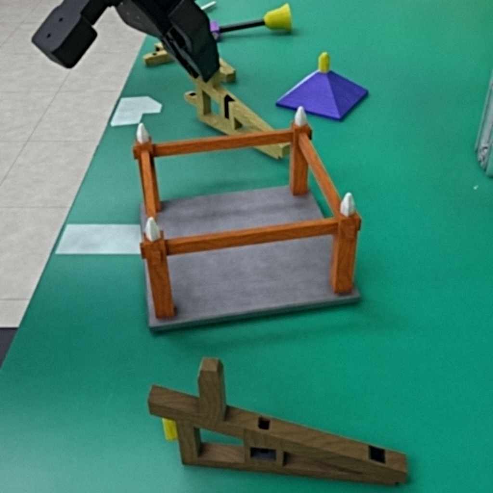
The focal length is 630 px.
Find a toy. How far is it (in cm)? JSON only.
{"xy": [278, 17], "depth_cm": 105.8}
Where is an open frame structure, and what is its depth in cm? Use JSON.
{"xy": [273, 248], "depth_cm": 60.9}
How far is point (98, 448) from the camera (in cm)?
45.2
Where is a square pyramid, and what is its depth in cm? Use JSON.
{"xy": [311, 96], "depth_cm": 84.6}
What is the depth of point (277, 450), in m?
0.41
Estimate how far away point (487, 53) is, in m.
0.99
